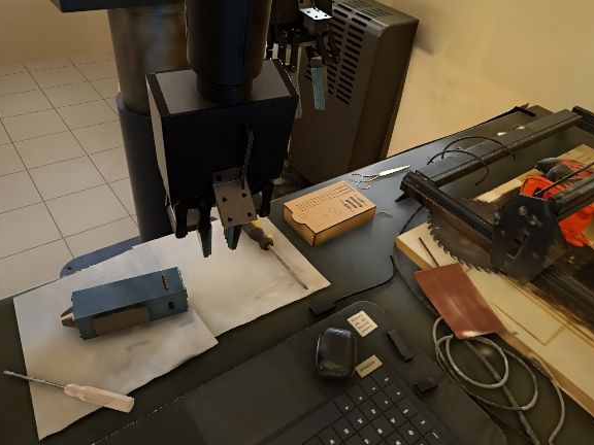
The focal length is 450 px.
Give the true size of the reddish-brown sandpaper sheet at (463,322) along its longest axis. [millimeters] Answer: 115
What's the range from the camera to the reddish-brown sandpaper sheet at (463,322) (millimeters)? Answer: 604
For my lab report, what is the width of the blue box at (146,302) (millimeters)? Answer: 59
